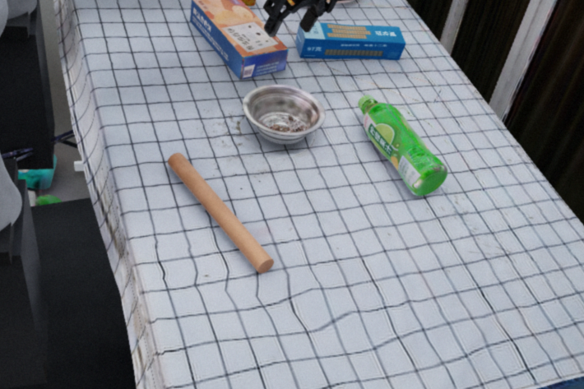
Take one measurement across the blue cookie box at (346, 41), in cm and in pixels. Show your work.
Actual size ≈ 21.3 cm
Endpoints: (295, 39), (405, 44)
Apparent size = √((405 - 295)² + (44 - 39)²) = 110 px
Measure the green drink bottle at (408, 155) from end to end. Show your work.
Actual size ≈ 18.8 cm
Endpoints: (366, 106), (436, 188)
Apparent size = √((436 - 366)² + (188 - 106)²) = 108 px
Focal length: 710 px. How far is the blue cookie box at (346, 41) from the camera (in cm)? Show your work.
Depth = focal length · actual size / apparent size = 710 · 21.3 / 110 = 137.5 cm
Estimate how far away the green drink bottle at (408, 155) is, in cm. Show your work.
Depth = focal length · actual size / apparent size = 710 · 18.8 / 108 = 123.6 cm
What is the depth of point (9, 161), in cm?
97.1
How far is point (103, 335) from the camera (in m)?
1.407
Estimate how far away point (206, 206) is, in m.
1.002
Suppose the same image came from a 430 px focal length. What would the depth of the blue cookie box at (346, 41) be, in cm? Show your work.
Depth = focal length · actual size / apparent size = 430 · 21.3 / 110 = 83.3 cm
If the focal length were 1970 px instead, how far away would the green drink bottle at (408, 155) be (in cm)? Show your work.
Depth = focal length · actual size / apparent size = 1970 · 18.8 / 108 = 342.9 cm
